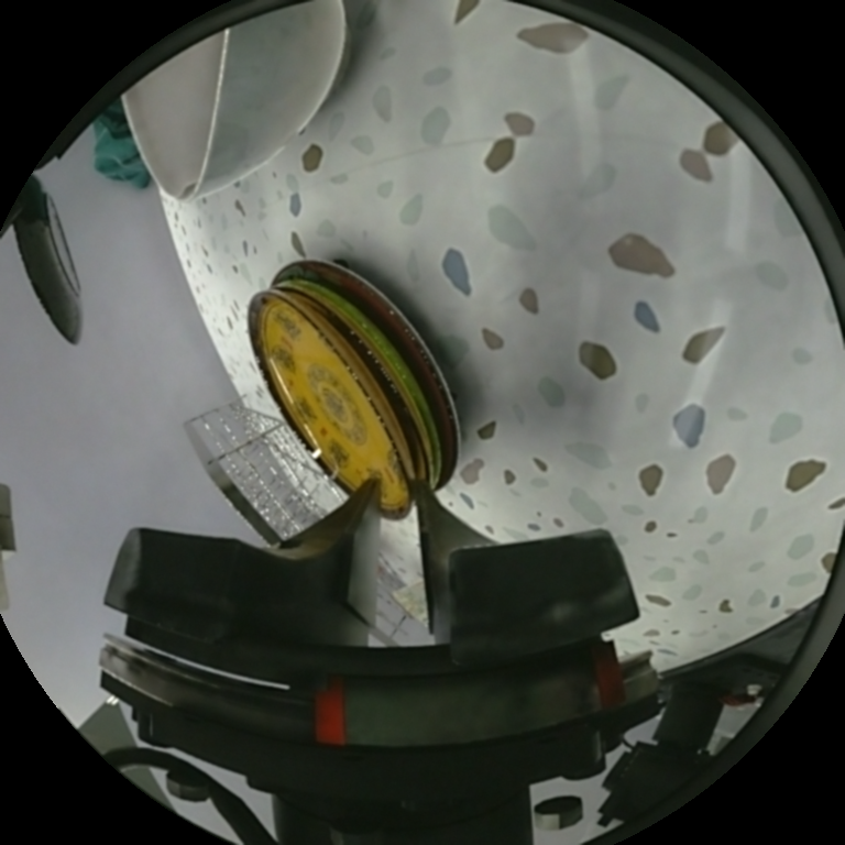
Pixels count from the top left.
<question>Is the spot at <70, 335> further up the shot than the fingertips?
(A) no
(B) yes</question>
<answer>B</answer>
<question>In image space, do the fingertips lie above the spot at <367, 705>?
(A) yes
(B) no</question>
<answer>A</answer>
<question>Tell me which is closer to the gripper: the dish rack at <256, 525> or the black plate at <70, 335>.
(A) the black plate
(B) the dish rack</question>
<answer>B</answer>
